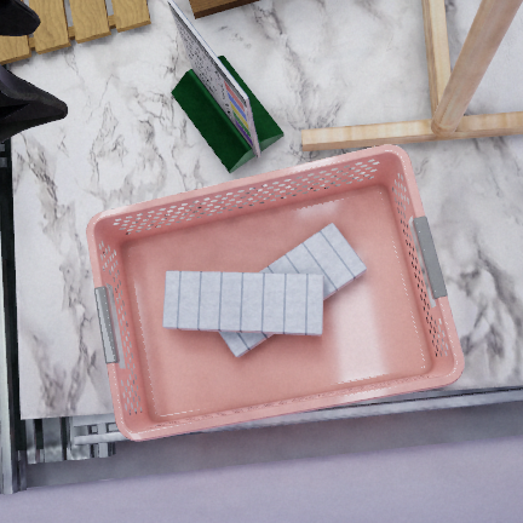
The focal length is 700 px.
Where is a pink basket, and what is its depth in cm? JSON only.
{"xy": [391, 319], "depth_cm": 66.1}
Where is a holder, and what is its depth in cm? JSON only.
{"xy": [222, 133], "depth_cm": 70.8}
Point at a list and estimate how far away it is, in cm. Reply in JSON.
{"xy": [210, 76], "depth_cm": 65.2}
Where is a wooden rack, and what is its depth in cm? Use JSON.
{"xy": [477, 53], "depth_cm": 50.3}
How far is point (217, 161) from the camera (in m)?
0.726
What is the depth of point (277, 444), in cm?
72.4
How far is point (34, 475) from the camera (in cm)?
76.9
